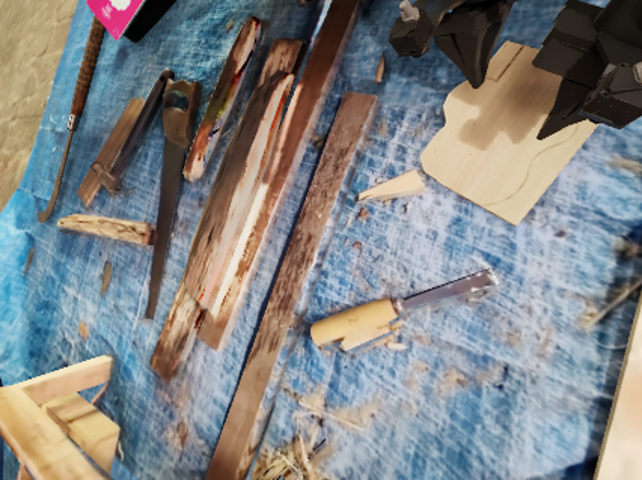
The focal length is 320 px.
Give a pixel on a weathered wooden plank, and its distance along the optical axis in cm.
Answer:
(231, 197), 47.4 cm

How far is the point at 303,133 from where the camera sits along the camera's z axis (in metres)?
0.470

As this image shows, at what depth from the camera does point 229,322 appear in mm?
500

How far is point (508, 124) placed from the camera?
37.6 cm

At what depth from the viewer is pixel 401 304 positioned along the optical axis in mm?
399

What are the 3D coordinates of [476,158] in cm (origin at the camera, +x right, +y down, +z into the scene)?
(17.7, -10.1, 38.6)

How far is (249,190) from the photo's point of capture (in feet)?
1.563

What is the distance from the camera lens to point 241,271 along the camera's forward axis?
49.6cm

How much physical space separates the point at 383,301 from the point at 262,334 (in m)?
0.185

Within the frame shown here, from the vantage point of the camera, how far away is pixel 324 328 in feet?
1.383

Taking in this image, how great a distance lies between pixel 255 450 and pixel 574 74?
0.563 meters

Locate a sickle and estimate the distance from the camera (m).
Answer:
[92, 60], 0.747 m

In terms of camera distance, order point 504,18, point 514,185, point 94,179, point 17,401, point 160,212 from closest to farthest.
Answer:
point 504,18, point 514,185, point 17,401, point 160,212, point 94,179

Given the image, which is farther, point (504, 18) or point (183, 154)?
point (183, 154)

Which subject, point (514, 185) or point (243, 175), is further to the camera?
point (243, 175)

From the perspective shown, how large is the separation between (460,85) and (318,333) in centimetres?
35.9

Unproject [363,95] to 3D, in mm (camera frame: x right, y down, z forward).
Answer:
(56, -209, 435)

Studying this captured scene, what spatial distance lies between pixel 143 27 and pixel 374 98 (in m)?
0.620

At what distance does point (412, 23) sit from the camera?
247mm

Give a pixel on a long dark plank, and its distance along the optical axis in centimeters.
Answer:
(324,202), 44.8 centimeters
